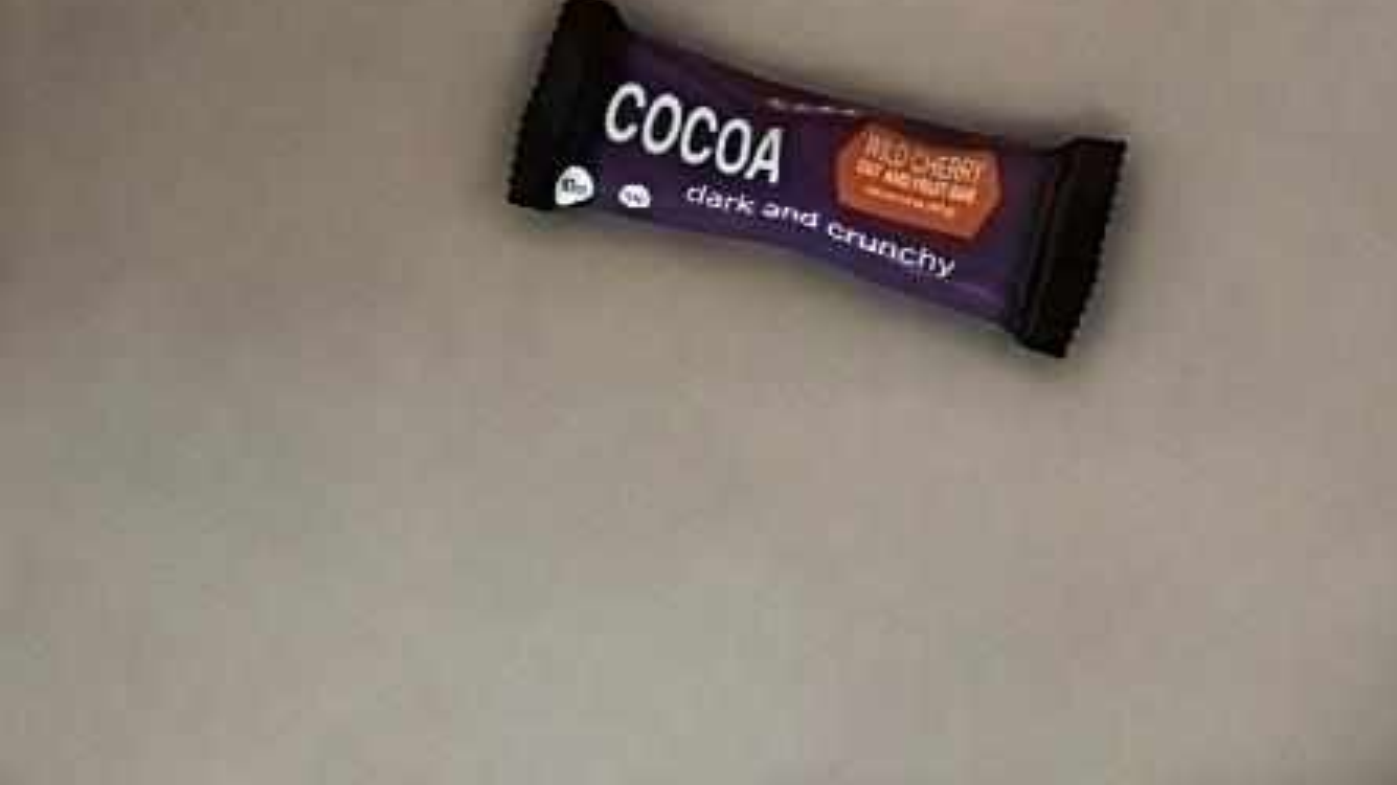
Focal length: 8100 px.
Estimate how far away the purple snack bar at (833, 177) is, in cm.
196.4
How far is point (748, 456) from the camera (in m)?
1.955
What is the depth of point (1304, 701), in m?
1.949
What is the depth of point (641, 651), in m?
1.940
